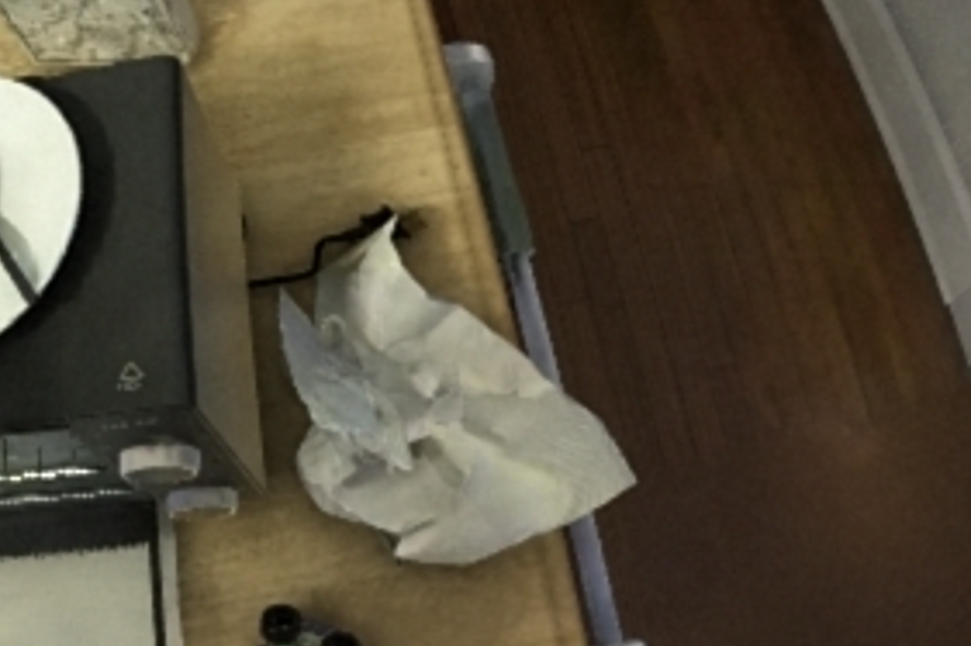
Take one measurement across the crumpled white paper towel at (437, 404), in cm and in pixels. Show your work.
True size: about 17.0 cm
Edge pixels: (328, 514), (504, 338)
Size in pixels = sqrt((504 - 328)^2 + (514 - 338)^2) = 249 px
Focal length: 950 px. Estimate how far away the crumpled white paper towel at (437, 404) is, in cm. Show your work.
Distance from the camera = focal length * true size / size in pixels = 950 * 17.0 / 249 = 64.9 cm
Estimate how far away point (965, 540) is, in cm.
140.6
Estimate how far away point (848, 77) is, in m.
1.75
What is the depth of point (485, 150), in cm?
82.7
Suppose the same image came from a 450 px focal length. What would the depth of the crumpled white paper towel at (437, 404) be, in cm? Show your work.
Distance from the camera = focal length * true size / size in pixels = 450 * 17.0 / 249 = 30.7 cm
